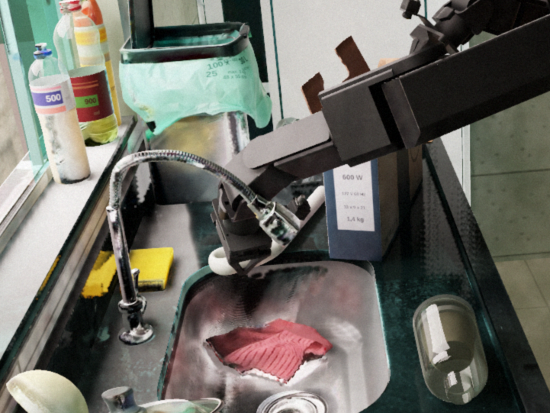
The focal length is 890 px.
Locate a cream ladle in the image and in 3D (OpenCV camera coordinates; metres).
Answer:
(71, 410), at (-0.171, 0.171, 0.757)

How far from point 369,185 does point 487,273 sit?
0.22 meters

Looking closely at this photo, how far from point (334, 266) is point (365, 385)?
217 mm

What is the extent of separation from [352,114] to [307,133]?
8.2 cm

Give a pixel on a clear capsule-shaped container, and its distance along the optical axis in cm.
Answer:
[461, 345], 103.7 cm

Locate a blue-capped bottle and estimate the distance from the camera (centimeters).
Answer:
(62, 153), 143.2 centimeters

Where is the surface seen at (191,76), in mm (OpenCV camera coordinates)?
(-148, -228, 1573)

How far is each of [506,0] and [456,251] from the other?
1.503 ft

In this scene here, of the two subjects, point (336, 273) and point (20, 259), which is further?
point (336, 273)

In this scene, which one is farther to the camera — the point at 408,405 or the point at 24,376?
the point at 408,405

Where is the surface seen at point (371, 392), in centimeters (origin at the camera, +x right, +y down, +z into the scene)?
(14.4, 27.7, 132.2)

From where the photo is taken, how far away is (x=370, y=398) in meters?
1.32

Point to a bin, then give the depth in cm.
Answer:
[132,52], 157.2 cm

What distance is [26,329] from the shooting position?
3.525ft

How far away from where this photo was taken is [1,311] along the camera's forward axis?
3.574 ft

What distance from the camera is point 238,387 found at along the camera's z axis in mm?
1401

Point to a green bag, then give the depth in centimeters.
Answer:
[224,80], 157.9 centimeters

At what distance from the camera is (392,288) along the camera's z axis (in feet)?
4.36

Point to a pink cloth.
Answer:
(271,356)

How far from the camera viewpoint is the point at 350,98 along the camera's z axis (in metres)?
1.09

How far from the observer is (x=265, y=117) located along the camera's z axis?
5.646 ft

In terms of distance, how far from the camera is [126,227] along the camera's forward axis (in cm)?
152.8

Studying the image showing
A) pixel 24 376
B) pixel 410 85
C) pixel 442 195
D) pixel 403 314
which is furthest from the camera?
pixel 442 195
